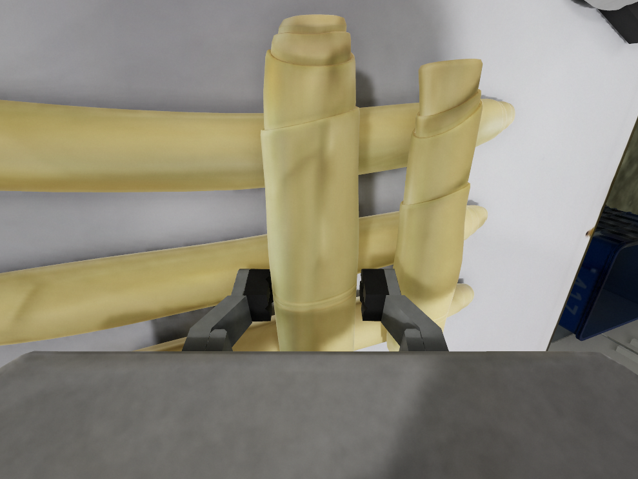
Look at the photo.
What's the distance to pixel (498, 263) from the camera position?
Pixel (498, 263) sits 27.4 centimeters from the camera.
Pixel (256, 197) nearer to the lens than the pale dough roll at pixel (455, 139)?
no
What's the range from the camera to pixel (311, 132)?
Seen from the camera, pixel (311, 132) lies at a depth of 10.6 centimeters.
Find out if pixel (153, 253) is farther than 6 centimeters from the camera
yes
